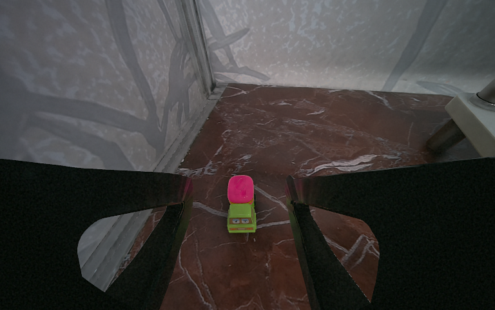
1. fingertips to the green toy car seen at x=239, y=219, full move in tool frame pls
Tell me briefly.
The gripper should go 0.3cm left, 4.9cm down and 5.5cm forward.
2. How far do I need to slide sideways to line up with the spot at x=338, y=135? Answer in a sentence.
The TCP must translate sideways to align with the spot at x=338, y=135, by 13.8cm right.
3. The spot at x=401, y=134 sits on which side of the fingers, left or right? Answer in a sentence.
To bring the tool in line with the spot at x=401, y=134, nudge it right.
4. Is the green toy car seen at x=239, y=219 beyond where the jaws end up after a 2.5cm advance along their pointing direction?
yes
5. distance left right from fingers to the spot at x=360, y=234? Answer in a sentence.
In the left-right direction, the spot at x=360, y=234 is displaced from the claw by 11.3cm right.
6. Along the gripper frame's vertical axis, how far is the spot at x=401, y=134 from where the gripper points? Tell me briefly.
Move 2.2cm up.
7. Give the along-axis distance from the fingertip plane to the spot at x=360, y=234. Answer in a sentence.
Along the gripper's pointing direction, the spot at x=360, y=234 lies ahead of the fingertips by 6.1cm.
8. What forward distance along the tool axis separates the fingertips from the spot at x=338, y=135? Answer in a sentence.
The forward distance from the fingertips along the gripper's pointing direction to the spot at x=338, y=135 is 16.5cm.
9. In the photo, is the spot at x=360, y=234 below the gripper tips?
Yes.
